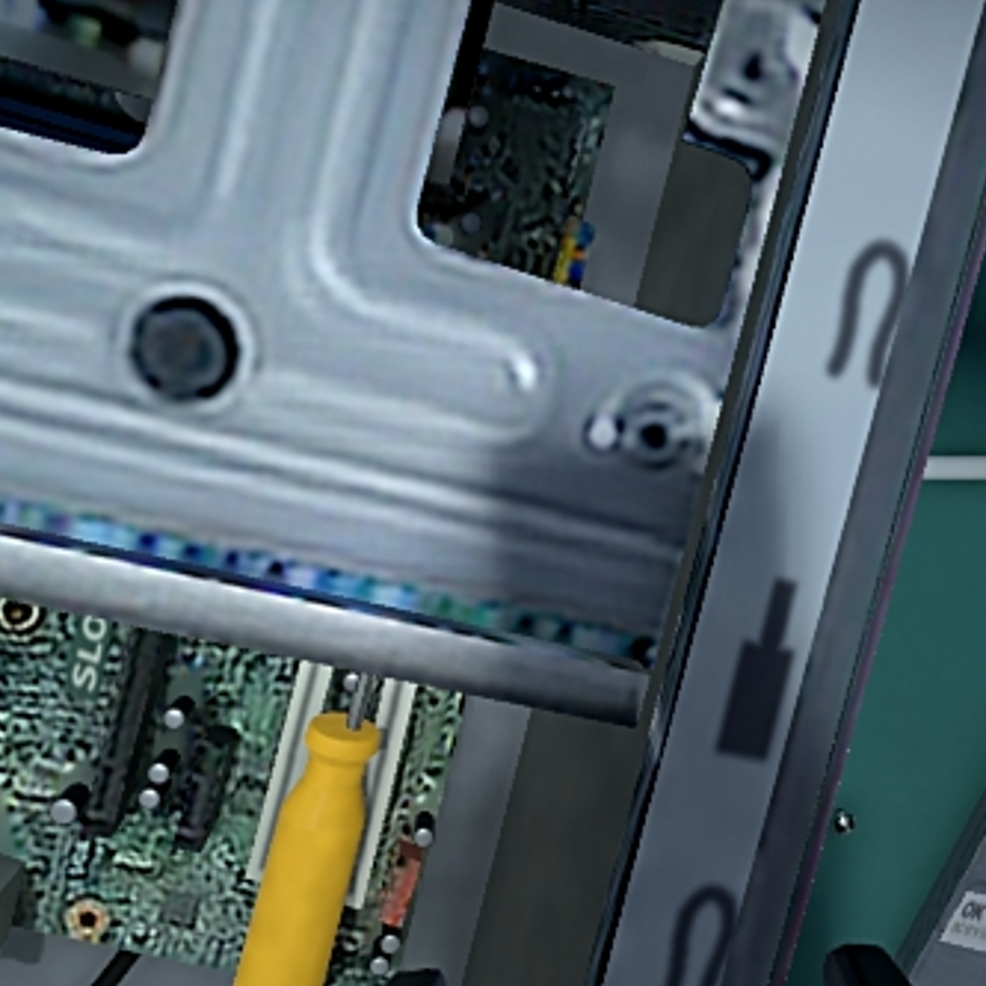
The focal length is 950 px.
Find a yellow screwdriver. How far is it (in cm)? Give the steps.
Pixel: (294, 972)
Edges: (271, 843), (353, 864)
Apparent size = √((353 - 271)² + (864 - 843)²) = 85 px
Actual size ≈ 1.9 cm
Depth = focal length · actual size / apparent size = 950 · 1.9 / 85 = 21.2 cm
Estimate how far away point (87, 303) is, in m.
0.100
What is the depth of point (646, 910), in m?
0.099
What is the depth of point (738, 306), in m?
0.111
